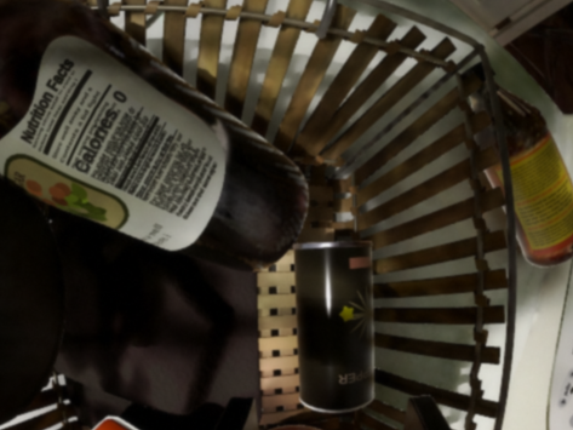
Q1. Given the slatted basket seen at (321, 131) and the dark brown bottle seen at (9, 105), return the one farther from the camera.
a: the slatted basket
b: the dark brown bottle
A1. a

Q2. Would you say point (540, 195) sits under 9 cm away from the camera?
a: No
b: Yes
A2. a

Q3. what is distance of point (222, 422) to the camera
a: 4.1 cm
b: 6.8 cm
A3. b

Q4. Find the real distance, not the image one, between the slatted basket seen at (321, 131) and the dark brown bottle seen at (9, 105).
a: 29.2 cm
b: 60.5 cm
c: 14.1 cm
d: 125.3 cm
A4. c

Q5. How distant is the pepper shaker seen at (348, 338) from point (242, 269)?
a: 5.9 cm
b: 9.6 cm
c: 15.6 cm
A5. a

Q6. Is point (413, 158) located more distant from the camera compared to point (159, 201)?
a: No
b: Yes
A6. b

